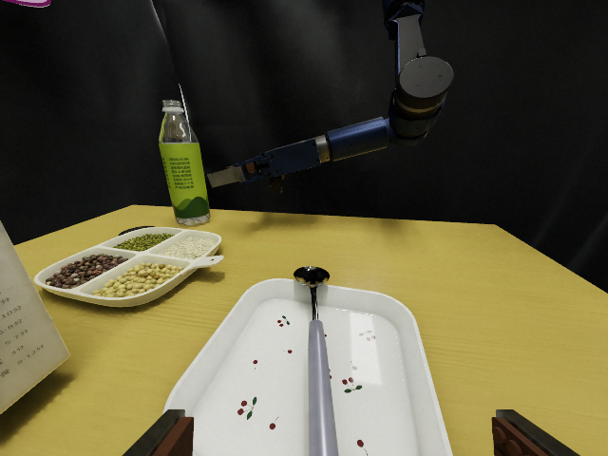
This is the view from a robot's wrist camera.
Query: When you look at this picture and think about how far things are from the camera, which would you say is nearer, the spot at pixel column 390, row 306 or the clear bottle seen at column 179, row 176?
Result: the spot at pixel column 390, row 306
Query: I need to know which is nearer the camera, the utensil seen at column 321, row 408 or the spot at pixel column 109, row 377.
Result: the utensil seen at column 321, row 408
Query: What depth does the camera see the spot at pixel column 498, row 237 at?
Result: approximately 39.5 centimetres
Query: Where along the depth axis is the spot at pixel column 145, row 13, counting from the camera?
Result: approximately 70.1 centimetres
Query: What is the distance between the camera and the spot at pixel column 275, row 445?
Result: approximately 12.8 centimetres
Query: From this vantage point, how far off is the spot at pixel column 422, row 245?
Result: approximately 36.5 centimetres
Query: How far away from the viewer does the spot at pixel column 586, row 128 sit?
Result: approximately 73.2 centimetres
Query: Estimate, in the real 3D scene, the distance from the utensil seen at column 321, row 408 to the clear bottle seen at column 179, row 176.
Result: approximately 39.8 centimetres
